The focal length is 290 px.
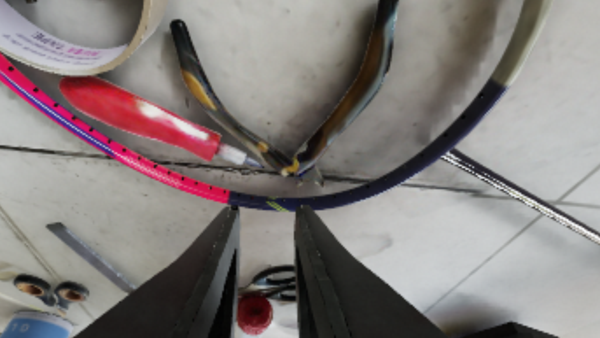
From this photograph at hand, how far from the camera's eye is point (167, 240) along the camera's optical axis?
225 millimetres

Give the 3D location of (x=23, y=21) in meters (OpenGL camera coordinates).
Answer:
(-0.120, 0.063, -0.112)

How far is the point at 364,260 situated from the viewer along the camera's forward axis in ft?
0.839

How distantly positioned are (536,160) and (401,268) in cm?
13.3

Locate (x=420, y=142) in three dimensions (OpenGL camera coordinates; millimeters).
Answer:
(67, 14, -174)

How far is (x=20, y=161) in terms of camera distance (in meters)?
0.162

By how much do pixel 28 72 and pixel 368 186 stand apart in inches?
7.57

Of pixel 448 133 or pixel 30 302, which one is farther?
pixel 30 302

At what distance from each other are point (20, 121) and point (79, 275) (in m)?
0.187

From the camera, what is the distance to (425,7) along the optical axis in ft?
0.421

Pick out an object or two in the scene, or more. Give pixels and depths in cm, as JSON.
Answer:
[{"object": "masking tape roll", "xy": [25, 42], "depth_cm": 10.7}, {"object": "red handled screwdriver", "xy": [83, 90], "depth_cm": 12.1}, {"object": "black handled scissors", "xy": [273, 291], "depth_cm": 28.0}]

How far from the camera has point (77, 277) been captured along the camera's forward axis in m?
0.259

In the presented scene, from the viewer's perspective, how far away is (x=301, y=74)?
0.465 feet

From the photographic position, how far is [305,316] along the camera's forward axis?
0.083 metres

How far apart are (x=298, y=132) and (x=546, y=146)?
14.1 cm

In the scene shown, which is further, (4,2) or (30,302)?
(30,302)

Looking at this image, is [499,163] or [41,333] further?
[41,333]

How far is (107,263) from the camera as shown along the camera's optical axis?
0.779ft
